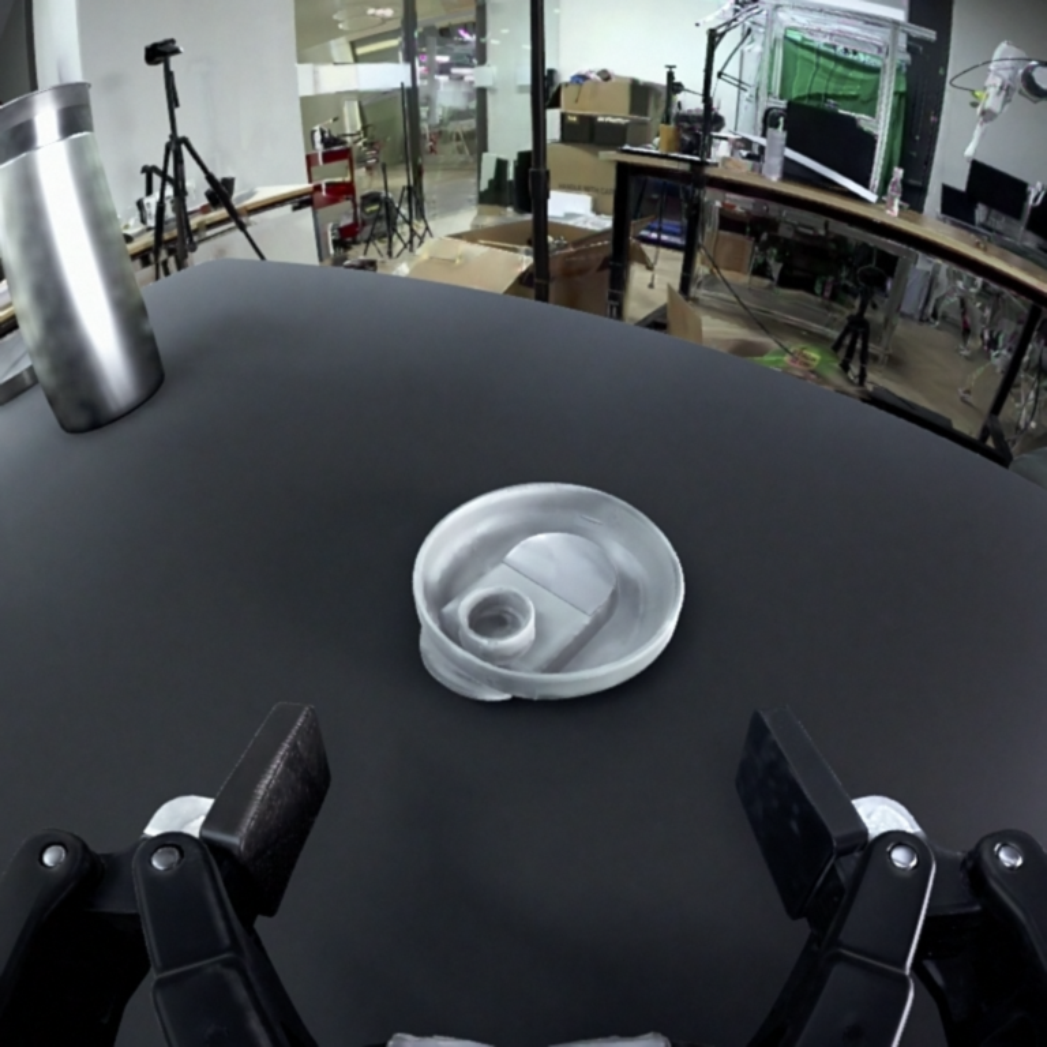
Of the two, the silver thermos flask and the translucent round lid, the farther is the silver thermos flask.
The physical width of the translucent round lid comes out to 8.4 cm.
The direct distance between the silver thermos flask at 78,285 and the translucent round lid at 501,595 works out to 31.8 cm.
